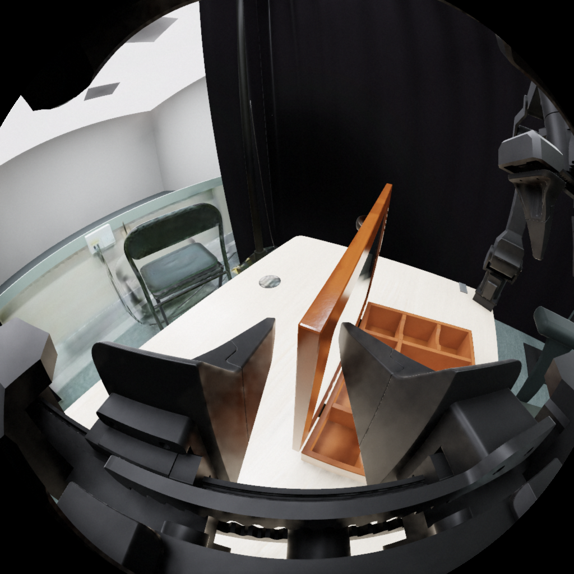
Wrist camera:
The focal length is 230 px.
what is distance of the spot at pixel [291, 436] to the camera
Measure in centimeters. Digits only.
24.1
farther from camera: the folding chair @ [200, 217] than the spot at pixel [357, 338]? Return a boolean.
True
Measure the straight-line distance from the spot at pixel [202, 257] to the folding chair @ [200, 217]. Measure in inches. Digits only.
10.9
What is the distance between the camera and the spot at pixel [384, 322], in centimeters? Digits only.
36.2
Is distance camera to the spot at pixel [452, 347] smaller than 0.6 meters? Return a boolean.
True
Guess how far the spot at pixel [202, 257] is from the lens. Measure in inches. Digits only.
42.9
